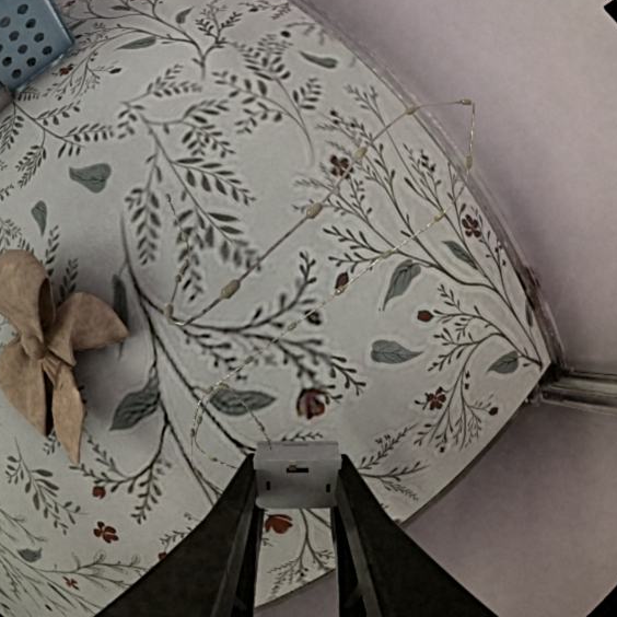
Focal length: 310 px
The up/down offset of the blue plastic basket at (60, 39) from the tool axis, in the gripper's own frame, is 22.4 cm up.
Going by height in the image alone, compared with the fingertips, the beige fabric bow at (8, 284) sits higher.
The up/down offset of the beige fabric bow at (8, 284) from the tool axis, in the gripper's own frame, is 6.0 cm up.
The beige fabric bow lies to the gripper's left.
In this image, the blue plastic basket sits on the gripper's left.
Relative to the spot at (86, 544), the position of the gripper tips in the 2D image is higher.
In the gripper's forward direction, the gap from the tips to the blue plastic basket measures 12.8 cm.
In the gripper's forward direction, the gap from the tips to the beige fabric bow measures 2.2 cm.
